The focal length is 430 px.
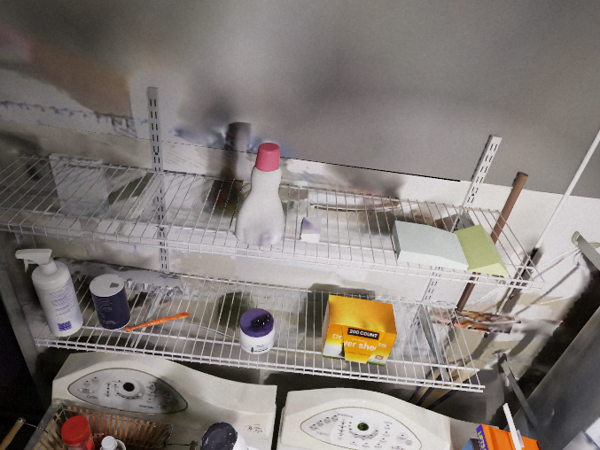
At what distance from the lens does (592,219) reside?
4.063ft

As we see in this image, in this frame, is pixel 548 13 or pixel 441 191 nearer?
pixel 548 13

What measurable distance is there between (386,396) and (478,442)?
0.881ft

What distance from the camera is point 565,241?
1286 mm

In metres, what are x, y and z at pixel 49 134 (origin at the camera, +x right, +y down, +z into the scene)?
(-0.663, -0.240, 1.133)

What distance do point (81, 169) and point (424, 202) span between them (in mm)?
950

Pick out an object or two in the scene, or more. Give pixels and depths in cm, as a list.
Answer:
- orange fabric softener box (354, 324): 112.3 cm
- pale grey block (438, 245): 97.7 cm
- light green block (470, 240): 103.2 cm

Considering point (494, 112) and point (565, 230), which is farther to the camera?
point (565, 230)

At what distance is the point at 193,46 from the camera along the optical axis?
39.08 inches

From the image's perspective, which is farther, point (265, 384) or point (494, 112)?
point (265, 384)

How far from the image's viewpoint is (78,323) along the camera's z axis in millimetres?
1149

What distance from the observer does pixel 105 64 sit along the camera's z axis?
1.02 m

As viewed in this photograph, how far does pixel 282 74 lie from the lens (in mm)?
1025

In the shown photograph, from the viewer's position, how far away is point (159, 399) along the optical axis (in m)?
1.28

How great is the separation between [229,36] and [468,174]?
2.315 ft

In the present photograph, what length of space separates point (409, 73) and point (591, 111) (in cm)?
45.9

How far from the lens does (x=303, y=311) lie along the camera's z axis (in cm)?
149.3

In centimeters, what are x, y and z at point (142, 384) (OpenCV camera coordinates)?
(-46.6, 47.0, 127.2)
